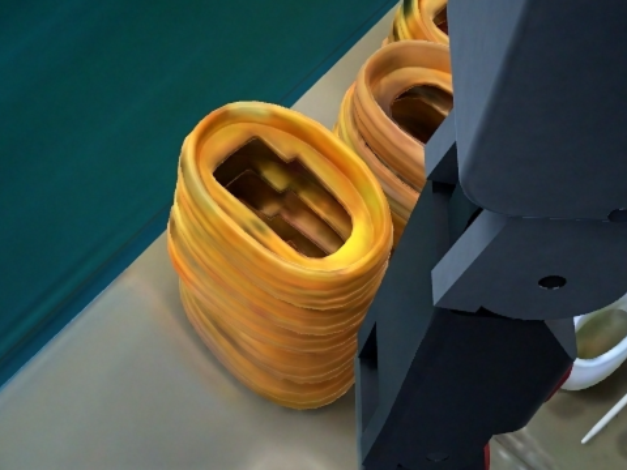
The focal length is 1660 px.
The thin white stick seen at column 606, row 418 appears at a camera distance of 27.2in.
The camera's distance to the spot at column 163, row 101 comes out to 29.7in.
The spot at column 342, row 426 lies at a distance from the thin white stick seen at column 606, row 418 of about 4.3in.
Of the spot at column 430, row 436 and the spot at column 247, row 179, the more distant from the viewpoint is the spot at column 247, row 179.
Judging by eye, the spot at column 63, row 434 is 26.1in from the camera.
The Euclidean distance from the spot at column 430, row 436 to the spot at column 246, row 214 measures 8.6in.
